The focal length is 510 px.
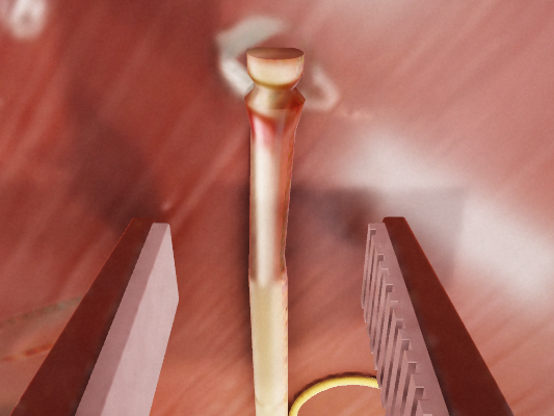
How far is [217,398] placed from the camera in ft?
0.456

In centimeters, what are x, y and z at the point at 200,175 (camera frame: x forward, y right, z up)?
(10.5, -1.6, 0.7)

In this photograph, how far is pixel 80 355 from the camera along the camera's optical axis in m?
0.067

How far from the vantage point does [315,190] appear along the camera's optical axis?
0.107m

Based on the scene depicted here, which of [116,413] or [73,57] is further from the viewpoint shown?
[73,57]

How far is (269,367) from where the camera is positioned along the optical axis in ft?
0.394

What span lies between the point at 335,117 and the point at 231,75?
0.84 inches

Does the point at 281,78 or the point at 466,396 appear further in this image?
the point at 281,78

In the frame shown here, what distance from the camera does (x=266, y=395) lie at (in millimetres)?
125

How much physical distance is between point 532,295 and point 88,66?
0.109 metres

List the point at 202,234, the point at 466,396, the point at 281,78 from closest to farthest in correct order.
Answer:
1. the point at 466,396
2. the point at 281,78
3. the point at 202,234

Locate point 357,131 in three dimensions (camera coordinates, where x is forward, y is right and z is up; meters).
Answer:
(0.100, 0.016, 0.015)

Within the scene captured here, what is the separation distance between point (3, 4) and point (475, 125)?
89mm

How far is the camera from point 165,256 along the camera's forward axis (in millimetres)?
95

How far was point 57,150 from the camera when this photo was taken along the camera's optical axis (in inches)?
4.04

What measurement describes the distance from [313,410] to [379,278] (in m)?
0.071

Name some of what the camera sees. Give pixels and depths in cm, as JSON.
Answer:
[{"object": "yellow rubber band", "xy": [351, 381], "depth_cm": 13.2}]

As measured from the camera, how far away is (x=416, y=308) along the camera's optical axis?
0.076 metres
